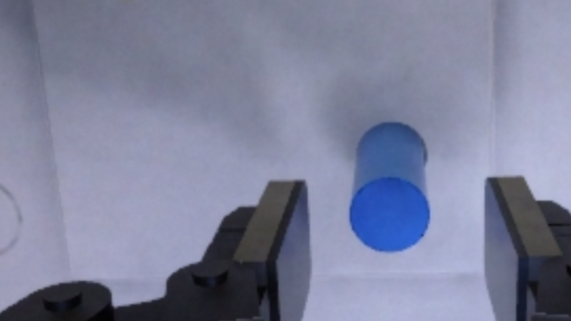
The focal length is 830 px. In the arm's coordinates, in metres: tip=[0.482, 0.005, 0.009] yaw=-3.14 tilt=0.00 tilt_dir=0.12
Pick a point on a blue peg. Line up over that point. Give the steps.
Blue peg: pixel (395, 153)
Going straight down, the gripper lands at: (396, 215)
Gap right in the picture ~ 0.000 m
Gap up in the picture ~ 0.008 m
Picture right, in the arm's axes = (cos(yaw), sin(yaw)) = (cos(-3.14), sin(-3.14)) = (-1.000, -0.002)
Picture up, in the arm's axes = (-sin(yaw), cos(yaw)) = (0.002, -1.000)
Move = gap right * picture right + gap up * picture up = 0.000 * (-1.000, -0.002) + 0.008 * (0.002, -1.000) = (0.000, -0.008) m
New position = tip + move = (0.482, 0.005) + (0.000, -0.008) = (0.482, -0.003) m
Length of the move = sqrt(0.000**2 + (-0.008)**2) = 0.008 m
Lined up to begin with (within 0.02 m)? 0.008 < 0.02, so yes
